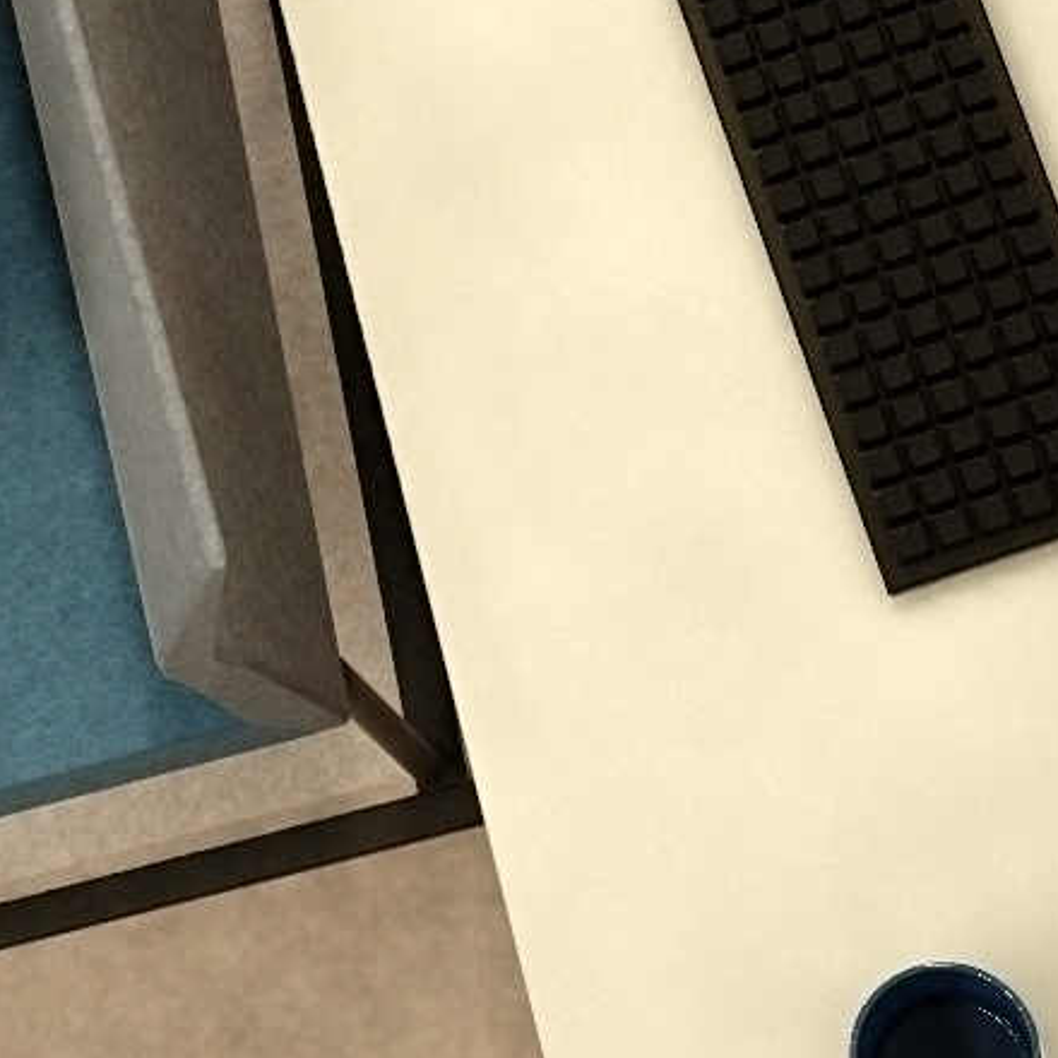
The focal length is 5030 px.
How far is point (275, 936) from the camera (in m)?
3.05
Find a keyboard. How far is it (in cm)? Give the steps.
Location: (840, 140)
Edge pixels: (765, 242), (1035, 146)
Size in pixels = sqrt((1035 - 765)**2 + (242 - 146)**2) = 287 px
Real size ~ 12.9 cm
Distance = focal length * real size / size in pixels = 5030 * 12.9 / 287 = 226.1 cm
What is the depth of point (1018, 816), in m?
2.24
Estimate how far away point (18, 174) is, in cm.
268.2
